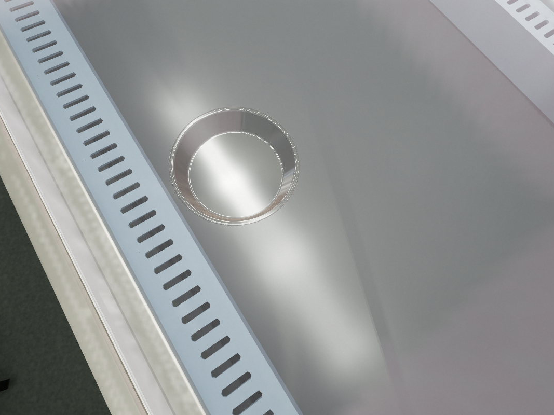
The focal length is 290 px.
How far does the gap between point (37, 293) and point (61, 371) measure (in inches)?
9.18

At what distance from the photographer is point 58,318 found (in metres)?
0.821

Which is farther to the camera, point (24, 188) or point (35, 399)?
point (35, 399)

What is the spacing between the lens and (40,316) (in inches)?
32.19

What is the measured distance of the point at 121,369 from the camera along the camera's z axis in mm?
149

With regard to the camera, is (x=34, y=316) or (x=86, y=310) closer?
(x=86, y=310)

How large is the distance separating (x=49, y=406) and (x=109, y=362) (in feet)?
3.040

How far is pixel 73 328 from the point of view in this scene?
0.152m

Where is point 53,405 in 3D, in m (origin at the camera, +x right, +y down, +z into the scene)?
(-0.605, 0.536, 0.761)

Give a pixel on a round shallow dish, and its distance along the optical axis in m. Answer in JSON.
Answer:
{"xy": [207, 176], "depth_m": 0.180}

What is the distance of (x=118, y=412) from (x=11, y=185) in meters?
0.145

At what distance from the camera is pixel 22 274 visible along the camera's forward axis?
33.26 inches

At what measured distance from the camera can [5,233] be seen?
87.3cm

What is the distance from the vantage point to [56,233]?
166 millimetres

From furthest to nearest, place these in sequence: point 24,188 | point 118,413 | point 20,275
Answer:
1. point 20,275
2. point 24,188
3. point 118,413

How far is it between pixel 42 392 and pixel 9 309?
0.836 feet

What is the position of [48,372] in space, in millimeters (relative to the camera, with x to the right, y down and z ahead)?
(-634, 459, 781)

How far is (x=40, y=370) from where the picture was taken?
2.561 ft
